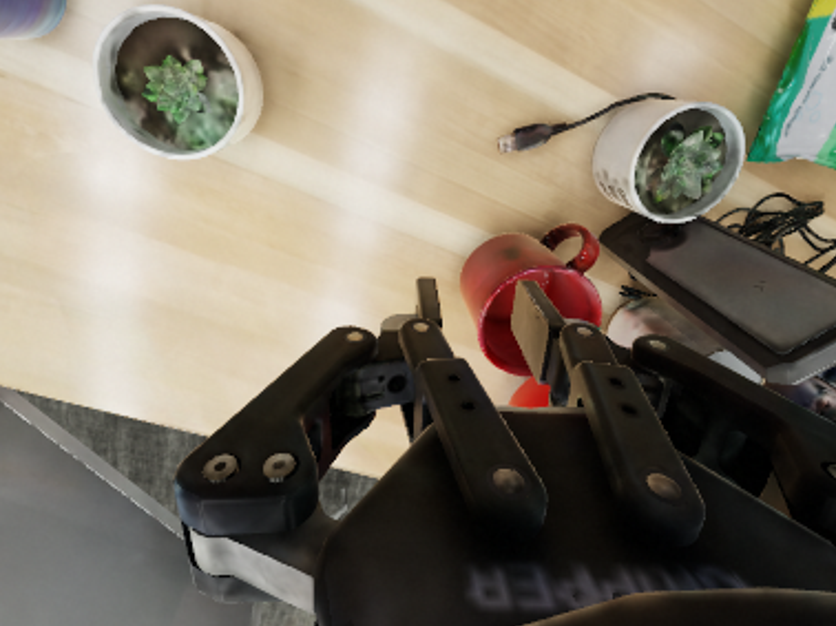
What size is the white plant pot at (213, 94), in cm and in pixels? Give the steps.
Real span ~ 8.1 cm
Edge pixels: (143, 147), (207, 20)
Span in pixels = sqrt((207 - 143)**2 + (147 - 20)**2) = 142 px
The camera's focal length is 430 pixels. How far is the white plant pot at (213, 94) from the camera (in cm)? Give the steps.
Depth = focal length * real span / span in pixels = 430 * 8.1 / 142 = 24.5 cm
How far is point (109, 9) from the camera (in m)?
0.267
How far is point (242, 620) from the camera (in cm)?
146.1
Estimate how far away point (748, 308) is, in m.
0.240
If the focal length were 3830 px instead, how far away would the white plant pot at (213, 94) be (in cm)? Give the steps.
Depth = focal length * real span / span in pixels = 3830 * 8.1 / 142 = 218.5 cm
